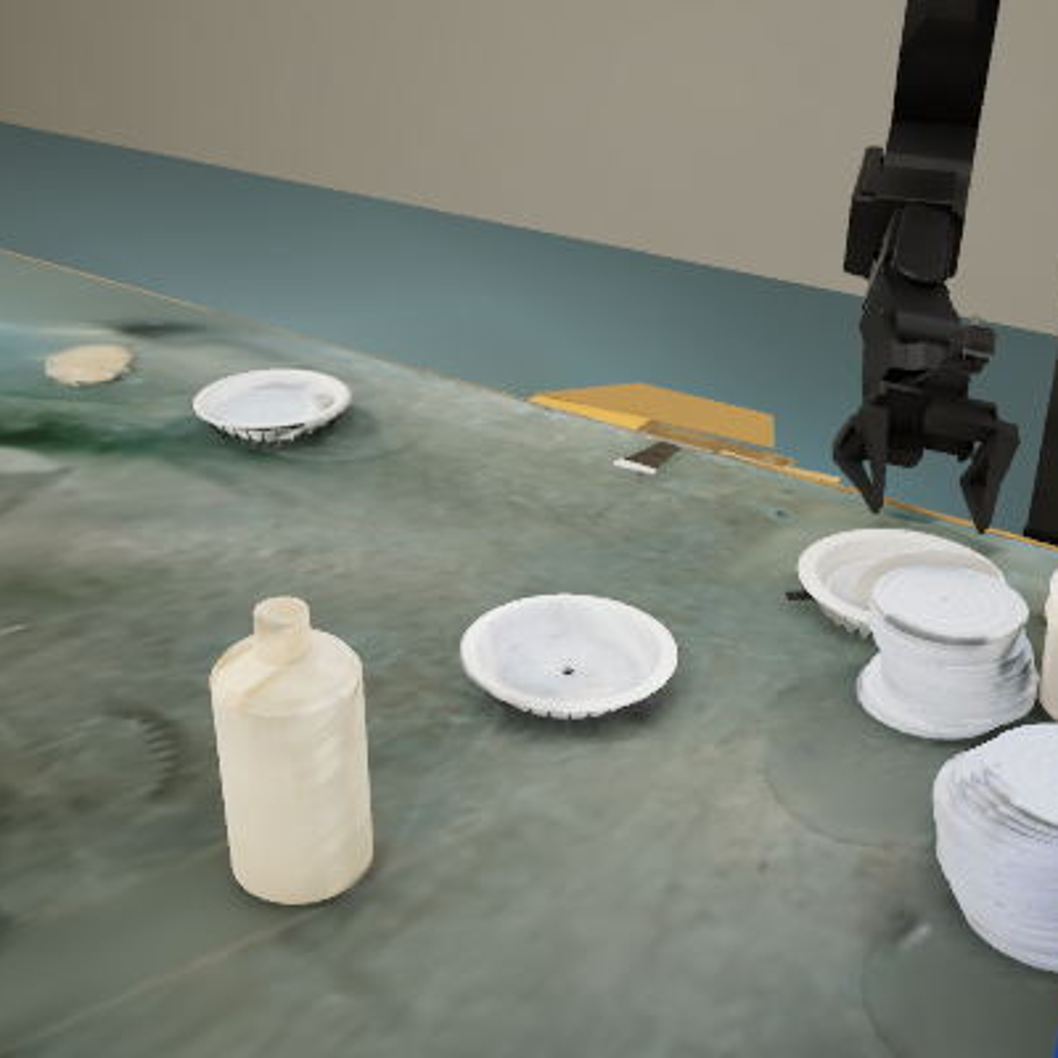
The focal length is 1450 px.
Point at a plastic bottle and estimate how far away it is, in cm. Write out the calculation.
Location: (324, 810)
Endpoints: (222, 774), (367, 761)
Apparent size = √((367 − 222)² + (774 − 761)²) = 146 px
Physical size ≈ 8.8 cm
Depth = focal length × physical size ÷ apparent size = 1450 × 8.8 ÷ 146 = 87.4 cm
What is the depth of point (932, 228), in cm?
129.8
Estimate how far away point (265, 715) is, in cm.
83.5
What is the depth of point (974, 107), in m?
1.418
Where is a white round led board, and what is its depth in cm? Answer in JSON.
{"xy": [860, 585], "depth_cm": 114.9}
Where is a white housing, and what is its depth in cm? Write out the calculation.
Location: (575, 636)
Endpoints: (460, 661), (676, 661)
Apparent size = 676 − 460 = 216 px
Physical size ≈ 16.3 cm
Depth = focal length × physical size ÷ apparent size = 1450 × 16.3 ÷ 216 = 109.4 cm
